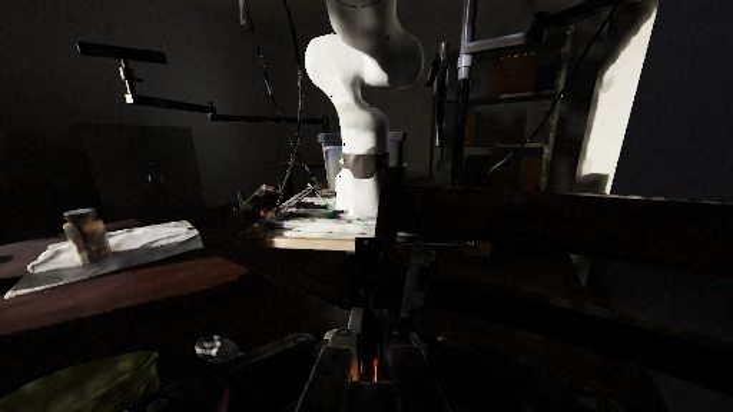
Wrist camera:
Query: The chair near (677, 222) left of the gripper?
Result: no
Query: How far should the end effector advance along its axis to be level with the chair near (677, 222)? Use a full sentence.
Result: The chair near (677, 222) lies ahead of the gripper tips, along the gripper axis, by 69 millimeters.
